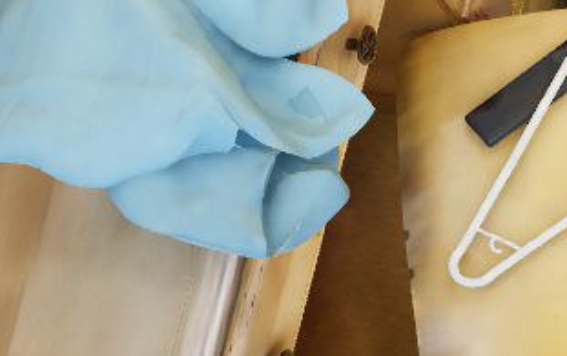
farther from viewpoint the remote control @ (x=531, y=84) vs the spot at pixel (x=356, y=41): the remote control @ (x=531, y=84)
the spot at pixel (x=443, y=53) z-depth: 83.6 centimeters
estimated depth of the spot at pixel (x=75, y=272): 57.3 centimeters
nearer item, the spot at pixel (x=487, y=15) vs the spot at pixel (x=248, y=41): the spot at pixel (x=248, y=41)
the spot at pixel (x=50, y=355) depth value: 56.8 centimeters
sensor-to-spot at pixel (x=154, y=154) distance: 45.3 centimeters
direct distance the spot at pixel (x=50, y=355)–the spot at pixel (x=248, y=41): 29.8 centimeters
